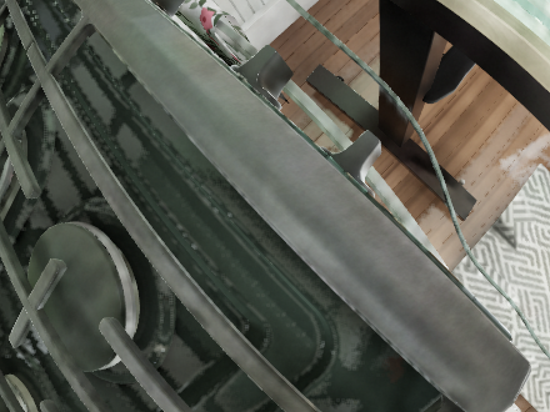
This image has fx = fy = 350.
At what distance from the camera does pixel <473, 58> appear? Its depth is about 266mm.
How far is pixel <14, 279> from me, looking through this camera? Maybe 174mm.
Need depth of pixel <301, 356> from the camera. Roughly 169mm.
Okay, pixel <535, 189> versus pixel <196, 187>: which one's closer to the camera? Pixel <196, 187> is in front.
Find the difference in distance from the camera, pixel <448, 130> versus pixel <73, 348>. Pixel <448, 130> is 774mm farther back.
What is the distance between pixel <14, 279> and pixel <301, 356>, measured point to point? The distance is about 181mm.
